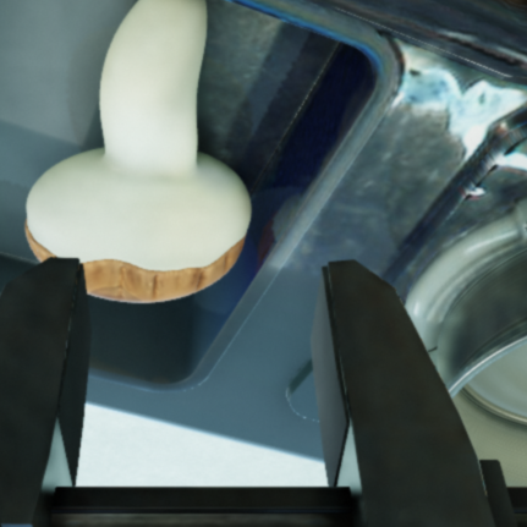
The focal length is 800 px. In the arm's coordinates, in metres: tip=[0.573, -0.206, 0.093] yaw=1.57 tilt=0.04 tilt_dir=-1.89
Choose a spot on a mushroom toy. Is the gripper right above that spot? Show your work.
Mushroom toy: pixel (185, 228)
Going straight down, the gripper lands at: (217, 59)
Offset right in the picture ≈ -0.006 m
Offset up in the picture ≈ -0.025 m
Picture right, in the arm's axes = (cos(yaw), sin(yaw)) = (cos(1.57), sin(1.57)) = (0.001, 1.000)
Picture up, in the arm's axes = (-sin(yaw), cos(yaw)) = (-1.000, 0.001)
Move = offset right · picture right + offset up · picture up = -0.006 · (0.001, 1.000) + (-0.025) · (-1.000, 0.001) = (0.025, -0.006) m
Goal = tip + move = (0.573, -0.206) + (0.025, -0.006) = (0.598, -0.212) m
Distance to move = √(0.025² + (-0.006)²) = 0.026 m
Lined up (within 0.02 m)? 0.026 ≥ 0.02, so no
